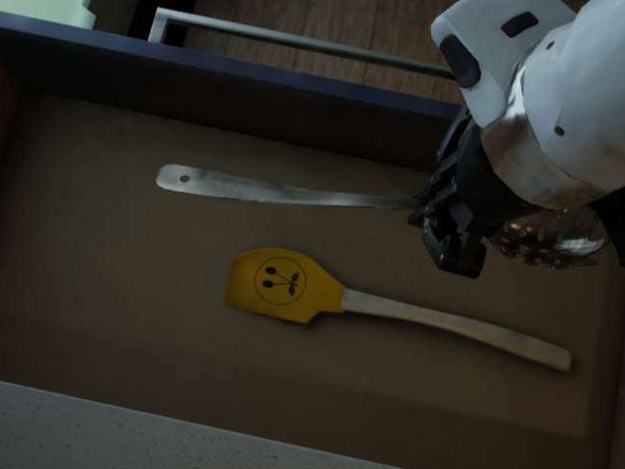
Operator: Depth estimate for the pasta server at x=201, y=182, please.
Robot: About 66.1 centimetres.
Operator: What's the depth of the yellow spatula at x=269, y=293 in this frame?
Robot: About 75.3 centimetres.
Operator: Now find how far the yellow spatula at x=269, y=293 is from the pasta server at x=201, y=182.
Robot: About 14.2 centimetres.
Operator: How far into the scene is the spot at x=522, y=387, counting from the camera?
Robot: About 74.0 centimetres.
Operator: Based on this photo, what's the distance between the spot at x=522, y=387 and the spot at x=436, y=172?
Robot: About 25.7 centimetres.
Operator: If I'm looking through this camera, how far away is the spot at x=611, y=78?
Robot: About 34.3 centimetres.
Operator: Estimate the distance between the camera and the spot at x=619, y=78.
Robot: About 33.9 centimetres.
